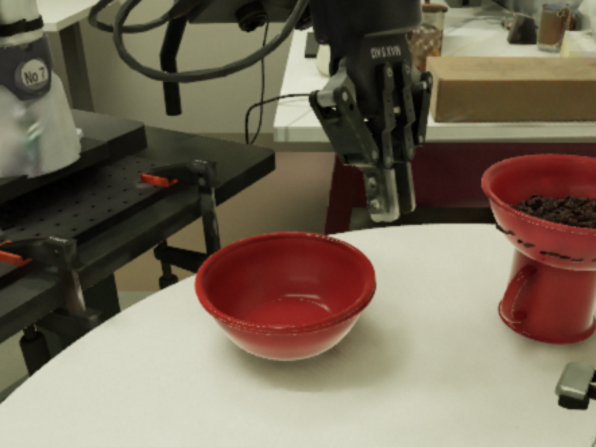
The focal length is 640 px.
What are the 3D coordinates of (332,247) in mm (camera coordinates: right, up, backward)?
(34, -24, -638)

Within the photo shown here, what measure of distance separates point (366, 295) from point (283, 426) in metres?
0.129

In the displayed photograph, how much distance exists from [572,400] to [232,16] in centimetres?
33.2

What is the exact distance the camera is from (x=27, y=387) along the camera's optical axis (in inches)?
21.58

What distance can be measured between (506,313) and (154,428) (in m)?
0.317

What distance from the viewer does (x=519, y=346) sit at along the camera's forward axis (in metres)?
0.583

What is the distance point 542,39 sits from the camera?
1.710 metres

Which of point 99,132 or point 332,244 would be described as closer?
point 332,244

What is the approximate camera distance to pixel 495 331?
1.983 ft

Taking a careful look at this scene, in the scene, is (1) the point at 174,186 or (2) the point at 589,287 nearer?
(2) the point at 589,287

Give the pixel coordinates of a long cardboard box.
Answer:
(571,100)

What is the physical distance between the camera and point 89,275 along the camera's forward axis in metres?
0.654

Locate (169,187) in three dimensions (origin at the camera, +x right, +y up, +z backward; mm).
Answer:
(-157, 43, -791)

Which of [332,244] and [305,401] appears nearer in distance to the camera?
[305,401]

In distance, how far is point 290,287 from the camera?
25.78 inches

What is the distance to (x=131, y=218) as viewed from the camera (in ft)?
2.427

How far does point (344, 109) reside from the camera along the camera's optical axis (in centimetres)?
40.1

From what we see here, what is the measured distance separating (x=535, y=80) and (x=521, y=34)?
733 mm
